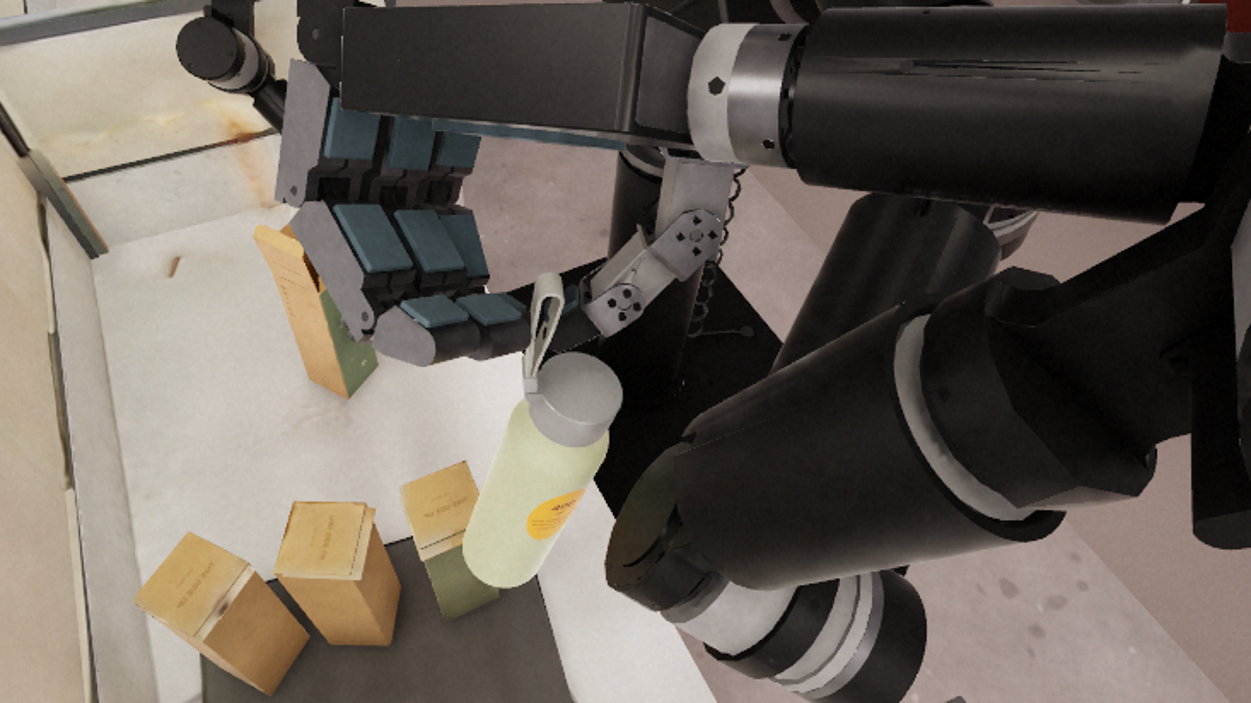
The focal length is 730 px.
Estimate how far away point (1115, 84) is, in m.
0.16
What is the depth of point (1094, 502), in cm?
17.9
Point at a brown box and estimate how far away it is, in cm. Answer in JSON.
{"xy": [342, 541], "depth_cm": 61.6}
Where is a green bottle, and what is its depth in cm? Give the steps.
Pixel: (521, 507)
Endpoints: (484, 482), (569, 517)
Size in the image = sqrt((569 - 484)^2 + (517 - 482)^2) = 92 px
True size: about 5.5 cm
Depth = focal length * true size / size in the image = 730 * 5.5 / 92 = 43.6 cm
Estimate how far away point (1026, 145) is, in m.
0.17
